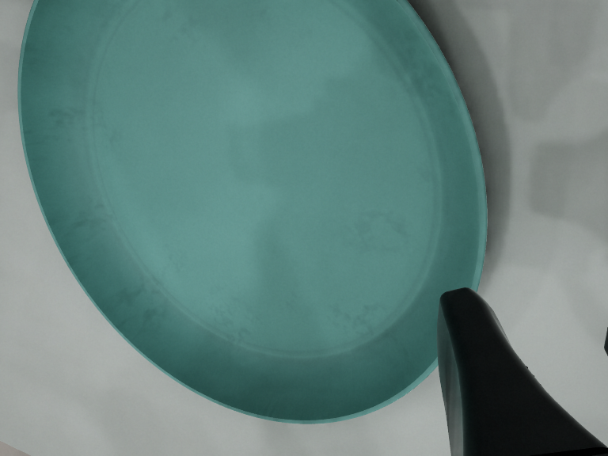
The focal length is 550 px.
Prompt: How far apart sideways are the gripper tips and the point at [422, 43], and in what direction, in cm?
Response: 1.6 centimeters left

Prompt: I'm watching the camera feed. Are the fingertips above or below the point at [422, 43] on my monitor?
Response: below

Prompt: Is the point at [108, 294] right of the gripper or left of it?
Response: left

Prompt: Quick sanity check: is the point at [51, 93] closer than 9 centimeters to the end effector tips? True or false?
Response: false

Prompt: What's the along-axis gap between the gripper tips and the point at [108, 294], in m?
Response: 0.132 meters

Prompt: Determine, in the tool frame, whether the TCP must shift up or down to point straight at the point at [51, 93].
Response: up

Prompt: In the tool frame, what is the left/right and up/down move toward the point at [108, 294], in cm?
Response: 14.3 centimeters left / 7.1 centimeters down

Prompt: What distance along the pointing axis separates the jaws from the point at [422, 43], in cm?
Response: 6.3 centimeters

